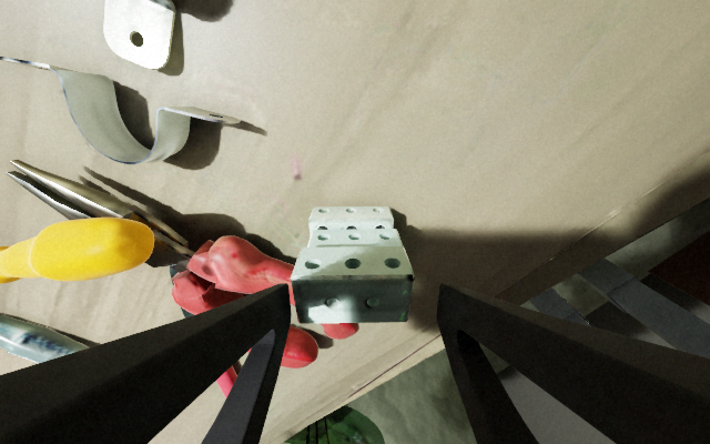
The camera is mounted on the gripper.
The estimated depth of the metal clamp at [88, 106] from the camera is 8 cm.
For the white block at [330, 281] versus pixel [700, 330], closer to the camera is the white block at [330, 281].
From the camera, pixel [315, 336] is more distant than the yellow screwdriver at [73, 262] by 8 cm.
The estimated depth of pixel [398, 256] from the camera is 8 cm.
Along the camera's viewing axis, pixel [398, 194] is 11 cm out.
The z-distance from the camera to pixel [270, 151] is 10 cm.
Measured from the camera, pixel [536, 63] is 8 cm away.
In this image, the depth of pixel [160, 96] is roughly 9 cm.
